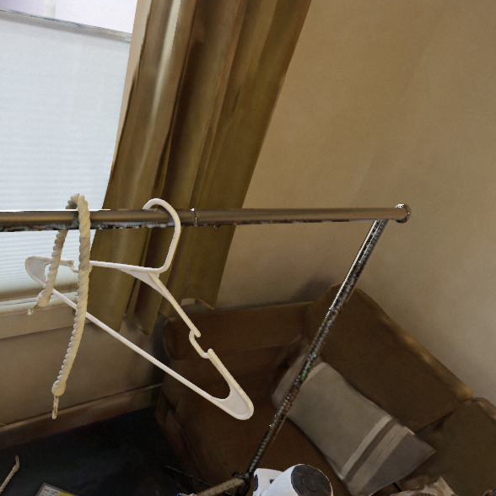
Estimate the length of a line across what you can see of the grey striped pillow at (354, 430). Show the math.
True span ≈ 28.8 cm
Endpoints: (329, 462), (376, 405)
Span in pixels = sqrt((376 - 329)^2 + (462 - 405)^2) = 74 px
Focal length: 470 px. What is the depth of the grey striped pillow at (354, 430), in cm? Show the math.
Distance = focal length * true span / span in pixels = 470 * 28.8 / 74 = 182.9 cm
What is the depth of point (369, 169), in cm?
233.1
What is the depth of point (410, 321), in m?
2.235
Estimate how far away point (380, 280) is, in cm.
234.7
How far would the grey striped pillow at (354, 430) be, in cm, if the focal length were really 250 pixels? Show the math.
Distance = focal length * true span / span in pixels = 250 * 28.8 / 74 = 97.3 cm
